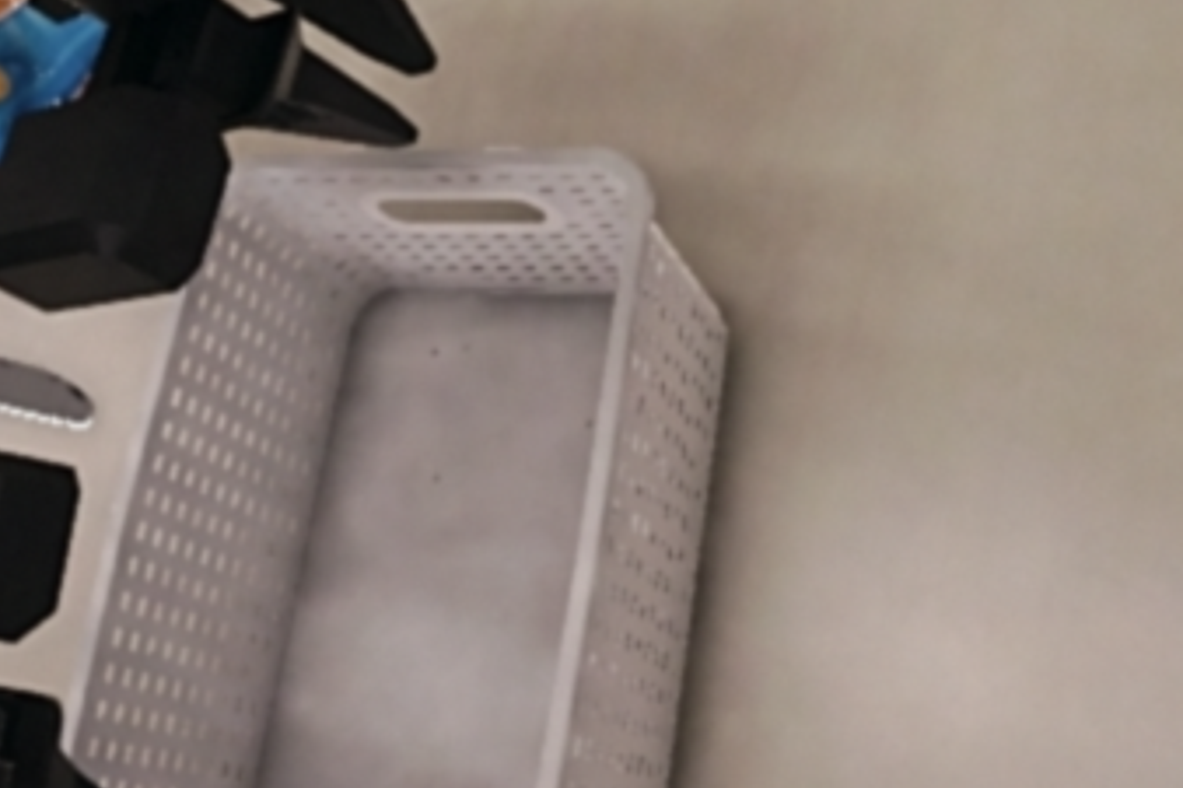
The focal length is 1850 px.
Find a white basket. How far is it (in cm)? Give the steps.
Location: (393, 747)
Edge pixels: (109, 524), (692, 603)
Span in the image = √((692 - 109)² + (603 - 524)²) = 588 px
Actual span ≈ 16.8 cm
Distance from the camera = focal length · actual span / span in the image = 1850 · 16.8 / 588 = 52.9 cm
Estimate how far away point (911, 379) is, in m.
0.526
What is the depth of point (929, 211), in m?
0.544
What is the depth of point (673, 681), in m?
0.513
